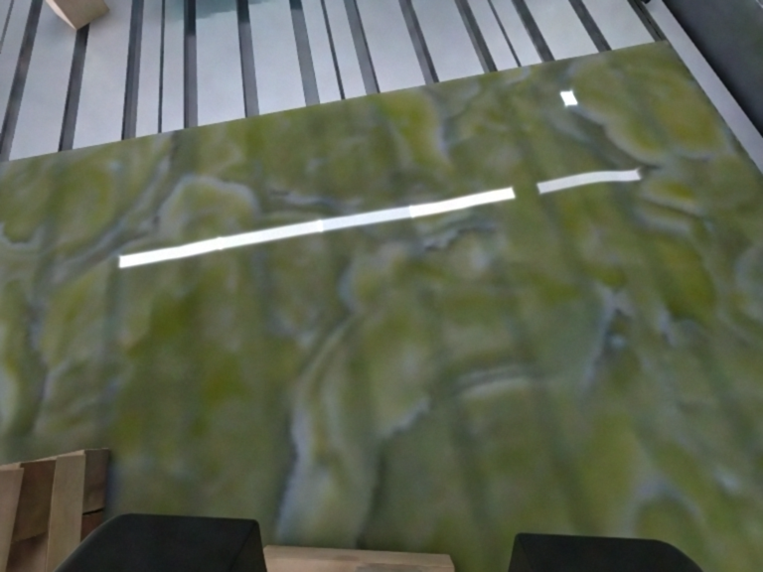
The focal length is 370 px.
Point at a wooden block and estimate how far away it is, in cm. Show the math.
Pixel: (25, 519)
Endpoints: (27, 462), (38, 535)
Size in pixels = √((38 − 27)² + (535 − 462)²) = 74 px
Physical size ≈ 2.5 cm
Distance = focal length × physical size / size in pixels = 370 × 2.5 / 74 = 12.5 cm
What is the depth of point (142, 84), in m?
0.255
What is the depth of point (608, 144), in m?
0.220
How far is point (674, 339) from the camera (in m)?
0.178
